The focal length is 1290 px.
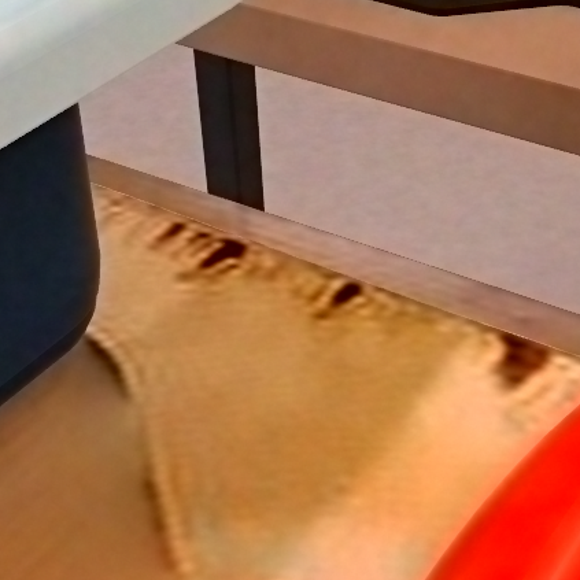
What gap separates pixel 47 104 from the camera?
0.17 m

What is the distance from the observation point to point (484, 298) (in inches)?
10.78

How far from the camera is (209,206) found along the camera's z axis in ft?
1.01

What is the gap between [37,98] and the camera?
0.17 meters

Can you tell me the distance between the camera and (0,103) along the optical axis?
16.0 centimetres

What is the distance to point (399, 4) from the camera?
1.357 feet

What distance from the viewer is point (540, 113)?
0.38 m

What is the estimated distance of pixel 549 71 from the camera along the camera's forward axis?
37.5 cm
